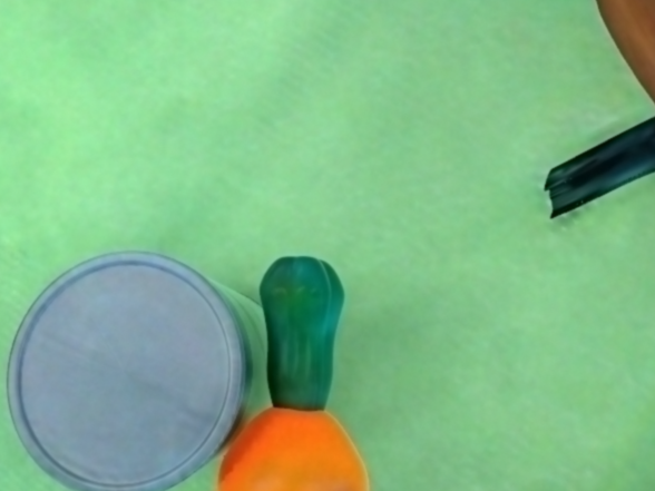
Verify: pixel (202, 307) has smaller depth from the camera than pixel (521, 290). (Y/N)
Y.
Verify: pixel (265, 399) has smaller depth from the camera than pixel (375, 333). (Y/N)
Y.
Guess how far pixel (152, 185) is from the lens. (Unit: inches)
7.3 inches.
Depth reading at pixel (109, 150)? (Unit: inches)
7.5 inches.
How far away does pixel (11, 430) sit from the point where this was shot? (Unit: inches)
7.0 inches.
